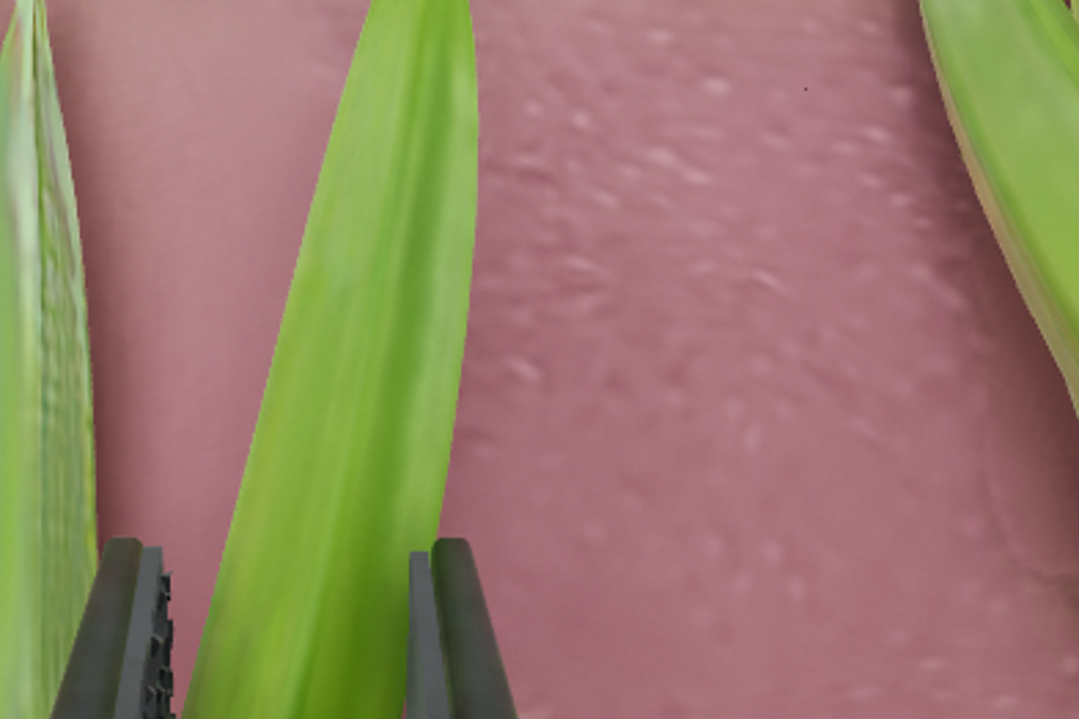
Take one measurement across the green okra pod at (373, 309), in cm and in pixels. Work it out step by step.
Real size ~ 2.1 cm
Edges: (291, 289), (466, 333)
Size in pixels = sqrt((466 - 291)**2 + (333 - 289)**2) = 180 px
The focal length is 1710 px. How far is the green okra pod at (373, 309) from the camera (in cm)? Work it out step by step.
Distance = focal length * real size / size in pixels = 1710 * 2.1 / 180 = 19.9 cm
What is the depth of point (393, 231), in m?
0.202
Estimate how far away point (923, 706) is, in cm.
22.8
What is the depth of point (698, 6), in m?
0.274
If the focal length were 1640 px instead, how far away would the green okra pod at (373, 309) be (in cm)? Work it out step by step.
Distance = focal length * real size / size in pixels = 1640 * 2.1 / 180 = 19.1 cm
